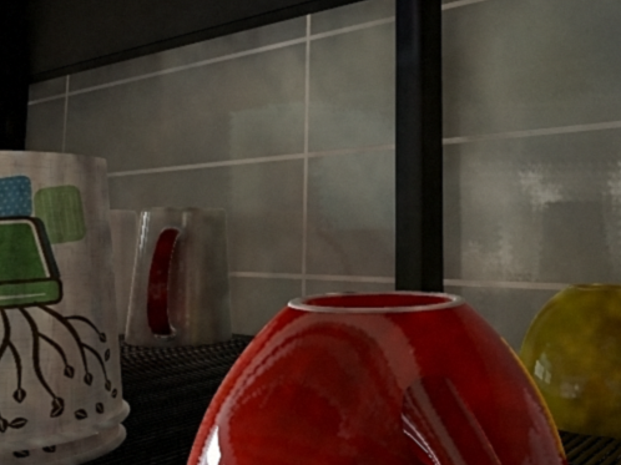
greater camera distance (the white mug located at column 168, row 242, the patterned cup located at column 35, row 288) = white mug
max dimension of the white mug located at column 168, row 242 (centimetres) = 11.1
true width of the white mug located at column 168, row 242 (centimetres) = 7.8
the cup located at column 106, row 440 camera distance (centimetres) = 29.6
